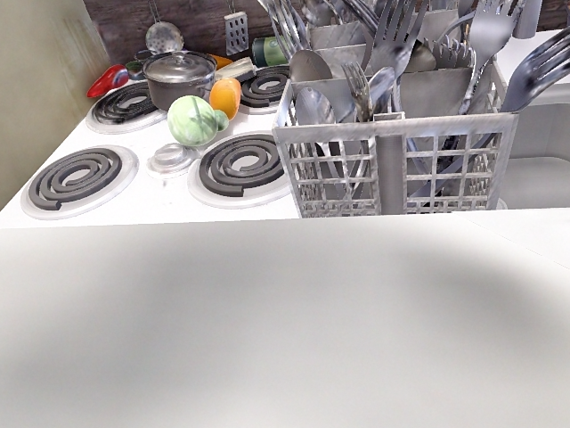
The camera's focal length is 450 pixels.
Tell me how far into the scene the silver fork at <365, 107> sits, measured from the camera. -> About 25.0cm.
Could you estimate how far the pale green toy vegetable at <193, 119> is from the camera? -> About 46.7cm.
Which has more distance from the camera: point <223, 129> or point <92, 86>? -> Point <92, 86>.
Looking from the camera, how much further away is point <427, 194> than point <568, 56>? -> About 10.7cm.
